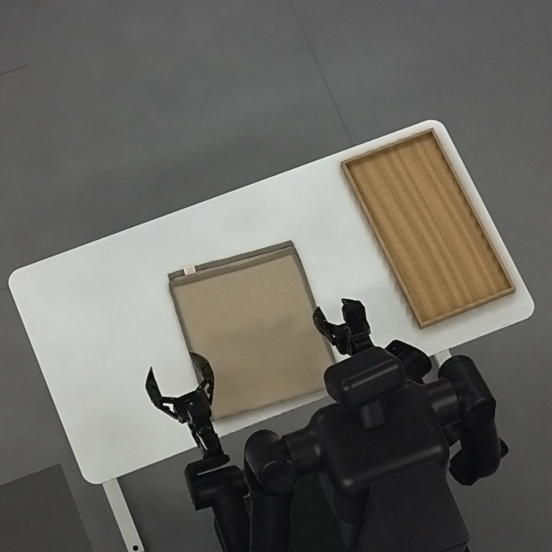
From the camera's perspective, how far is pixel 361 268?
462.8cm

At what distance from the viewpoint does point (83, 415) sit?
4.458 metres

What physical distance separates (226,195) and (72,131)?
1116 mm

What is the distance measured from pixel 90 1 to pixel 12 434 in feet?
4.779

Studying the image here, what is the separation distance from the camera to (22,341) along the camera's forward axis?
5388 mm

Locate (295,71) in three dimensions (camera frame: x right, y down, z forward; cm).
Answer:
(5.9, -63.8, 576.4)

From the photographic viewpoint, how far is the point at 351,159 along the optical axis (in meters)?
4.721

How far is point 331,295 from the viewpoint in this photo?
15.083 ft

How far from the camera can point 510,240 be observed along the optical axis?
18.155 feet

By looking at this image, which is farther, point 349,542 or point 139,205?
point 139,205

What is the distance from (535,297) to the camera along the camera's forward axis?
17.910 ft

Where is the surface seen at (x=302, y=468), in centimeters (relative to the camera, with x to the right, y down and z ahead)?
(5.5, 40.2, 385.3)

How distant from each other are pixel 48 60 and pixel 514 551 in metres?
2.087

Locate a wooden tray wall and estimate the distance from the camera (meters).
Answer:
(369, 154), 4.734 meters

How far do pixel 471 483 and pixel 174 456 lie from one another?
1.304 m

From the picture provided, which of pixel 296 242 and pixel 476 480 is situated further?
pixel 296 242

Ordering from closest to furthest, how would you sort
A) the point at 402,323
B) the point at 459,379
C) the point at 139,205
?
the point at 459,379
the point at 402,323
the point at 139,205

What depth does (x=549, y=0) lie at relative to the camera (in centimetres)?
587.8
